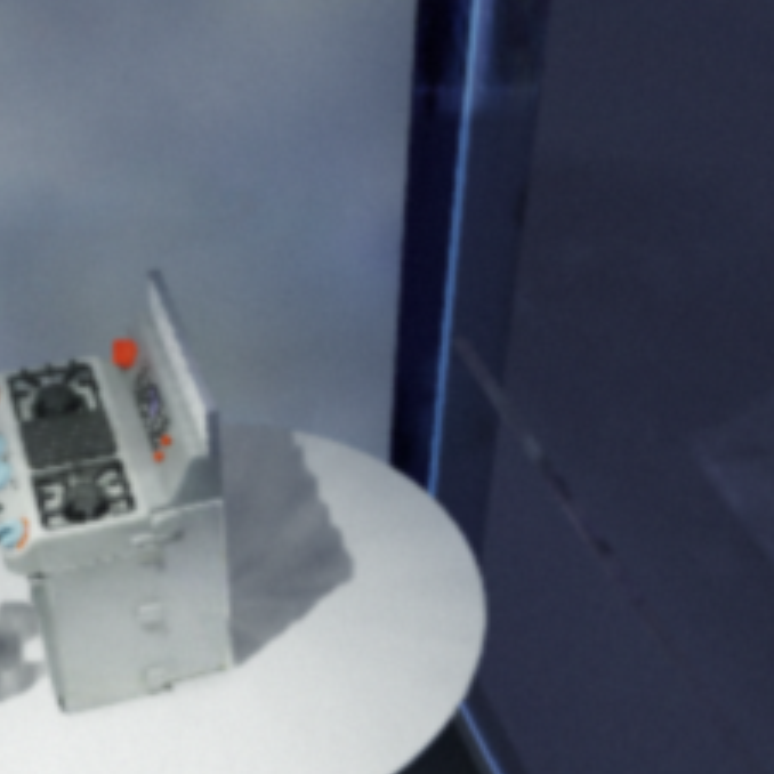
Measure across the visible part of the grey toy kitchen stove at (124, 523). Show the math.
Actual size ≈ 51.9 cm
Edges: (62, 363), (186, 681)
Apparent size = sqrt((186 - 62)^2 + (681 - 363)^2) = 341 px
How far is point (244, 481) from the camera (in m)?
2.425
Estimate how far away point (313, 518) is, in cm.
237.2
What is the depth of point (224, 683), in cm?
207.0
